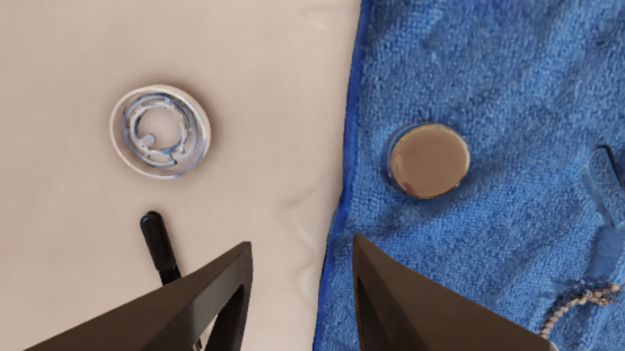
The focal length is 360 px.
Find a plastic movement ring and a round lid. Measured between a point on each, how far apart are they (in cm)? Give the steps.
Plastic movement ring: pixel (151, 138), depth ≈ 18.1 cm
Round lid: pixel (130, 157), depth ≈ 18.4 cm
Offset in the image plane ≈ 1.6 cm
Depth offset = 18.4 − 18.1 = 0.3 cm
Distance = √(offset in the image plane² + depth offset²) = √(1.6² + 0.3²) = 1.6 cm
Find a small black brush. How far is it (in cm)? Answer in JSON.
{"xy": [151, 228], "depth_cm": 20.0}
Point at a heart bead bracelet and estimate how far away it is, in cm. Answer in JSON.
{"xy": [559, 310], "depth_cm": 21.6}
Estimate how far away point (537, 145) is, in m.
0.19
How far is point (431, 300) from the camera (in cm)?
6.4
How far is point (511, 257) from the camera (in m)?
0.21
